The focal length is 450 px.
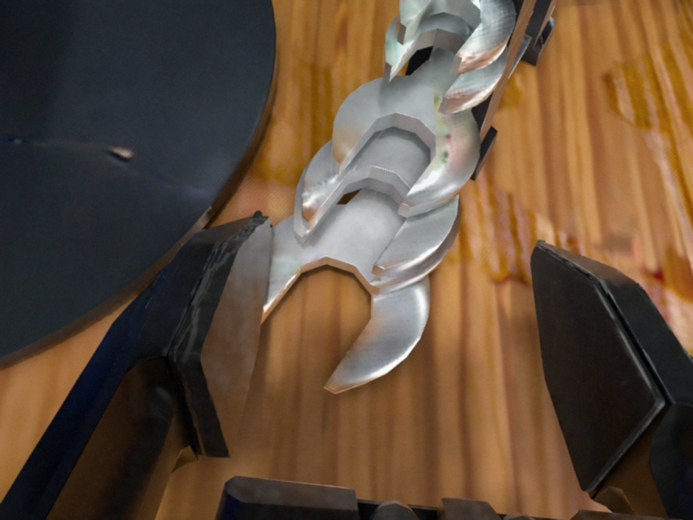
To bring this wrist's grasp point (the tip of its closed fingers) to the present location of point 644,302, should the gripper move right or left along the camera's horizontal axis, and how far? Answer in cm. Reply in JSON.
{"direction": "right", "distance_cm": 3.6}

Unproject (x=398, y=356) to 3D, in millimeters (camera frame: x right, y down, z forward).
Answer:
(12, 22, 104)

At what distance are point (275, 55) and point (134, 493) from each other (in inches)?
4.76

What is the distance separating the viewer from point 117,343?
0.229 feet

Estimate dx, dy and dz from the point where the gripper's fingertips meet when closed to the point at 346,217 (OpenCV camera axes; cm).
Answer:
(-1.2, -0.5, 0.5)

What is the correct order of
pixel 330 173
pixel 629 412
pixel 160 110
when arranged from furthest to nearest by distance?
pixel 160 110
pixel 330 173
pixel 629 412

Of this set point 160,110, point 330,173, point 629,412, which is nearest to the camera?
point 629,412

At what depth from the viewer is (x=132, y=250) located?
11.1cm

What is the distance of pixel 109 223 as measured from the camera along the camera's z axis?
112 mm

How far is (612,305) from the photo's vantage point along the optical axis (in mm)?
75

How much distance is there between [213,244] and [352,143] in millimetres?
36

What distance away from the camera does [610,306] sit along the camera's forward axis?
7.5 centimetres

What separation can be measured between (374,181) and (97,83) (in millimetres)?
81

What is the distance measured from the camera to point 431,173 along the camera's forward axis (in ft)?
0.305

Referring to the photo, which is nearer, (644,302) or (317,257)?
(644,302)

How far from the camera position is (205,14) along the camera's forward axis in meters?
0.135

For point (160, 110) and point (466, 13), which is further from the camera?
point (160, 110)

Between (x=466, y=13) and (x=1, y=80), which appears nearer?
(x=466, y=13)

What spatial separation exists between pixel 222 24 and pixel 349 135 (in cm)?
7.0

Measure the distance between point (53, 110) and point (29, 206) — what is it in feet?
0.091

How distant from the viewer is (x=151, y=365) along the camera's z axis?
61 mm

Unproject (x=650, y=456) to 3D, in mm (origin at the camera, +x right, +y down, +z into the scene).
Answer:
(42, 27, 63)

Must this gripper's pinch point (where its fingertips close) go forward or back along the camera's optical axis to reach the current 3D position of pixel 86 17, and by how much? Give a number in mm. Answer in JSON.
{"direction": "forward", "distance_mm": 20}

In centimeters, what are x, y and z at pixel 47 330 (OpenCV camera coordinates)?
(-6.9, 1.6, 10.4)

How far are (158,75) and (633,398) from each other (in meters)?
0.133

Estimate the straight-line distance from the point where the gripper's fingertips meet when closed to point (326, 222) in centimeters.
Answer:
1.9

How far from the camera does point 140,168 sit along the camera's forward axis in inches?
4.60
